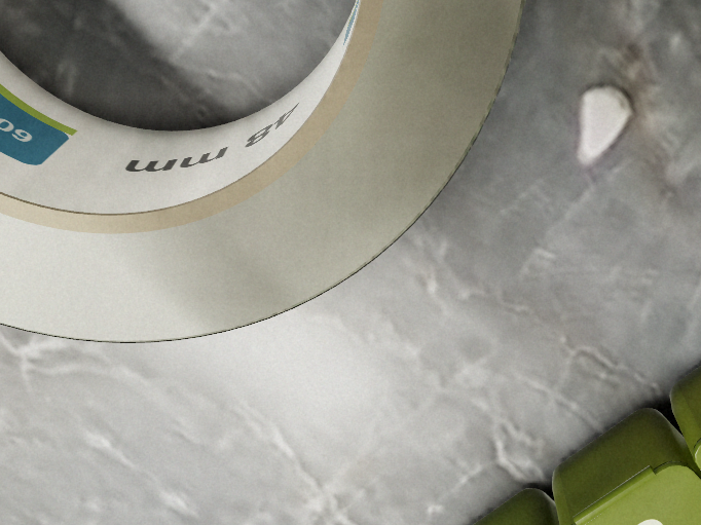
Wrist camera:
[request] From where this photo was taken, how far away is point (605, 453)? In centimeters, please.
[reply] 18.7 cm.
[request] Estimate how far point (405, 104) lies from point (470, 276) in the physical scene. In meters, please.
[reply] 0.063 m.
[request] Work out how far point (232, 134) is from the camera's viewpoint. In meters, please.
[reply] 0.162 m.
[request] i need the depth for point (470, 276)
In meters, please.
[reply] 0.182 m.
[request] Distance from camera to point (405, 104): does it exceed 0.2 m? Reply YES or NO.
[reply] NO.
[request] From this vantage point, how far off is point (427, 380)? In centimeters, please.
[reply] 19.2 cm.
